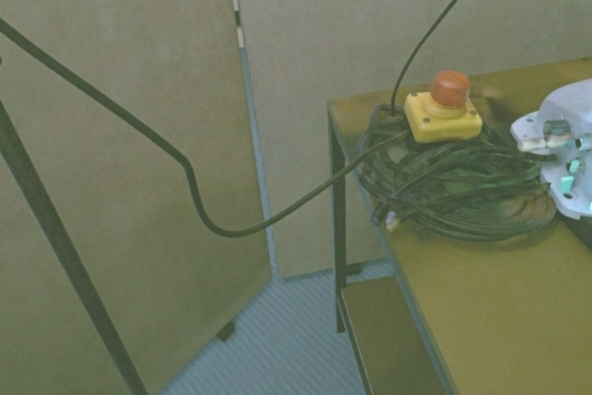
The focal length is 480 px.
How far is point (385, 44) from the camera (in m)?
0.86
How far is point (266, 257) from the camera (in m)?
1.11
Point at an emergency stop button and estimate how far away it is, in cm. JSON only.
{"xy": [440, 106], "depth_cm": 57.0}
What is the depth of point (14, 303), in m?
0.66
